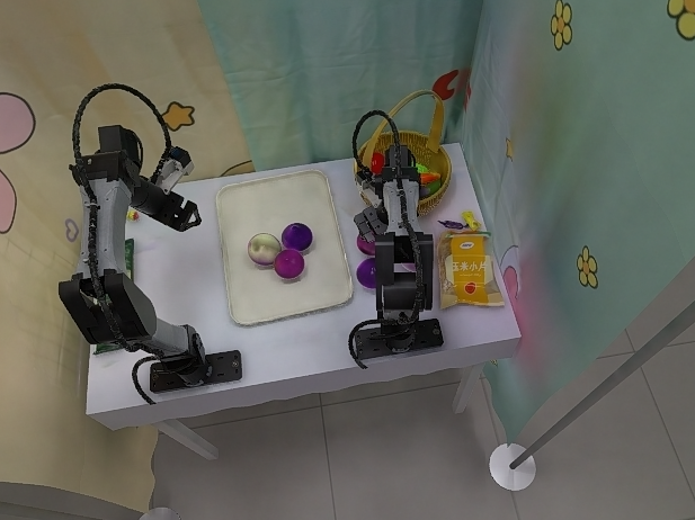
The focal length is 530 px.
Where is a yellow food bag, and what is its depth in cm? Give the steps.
Pixel: (471, 265)
Edges: (439, 270), (493, 267)
Apparent size = sqrt((493 - 439)^2 + (270 - 267)^2) = 54 px
True size ≈ 12.9 cm
Distance from the camera = focal length * true size / apparent size = 530 * 12.9 / 54 = 126.6 cm
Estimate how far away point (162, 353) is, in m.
0.974
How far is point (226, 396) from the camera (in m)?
1.210
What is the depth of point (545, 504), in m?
1.771
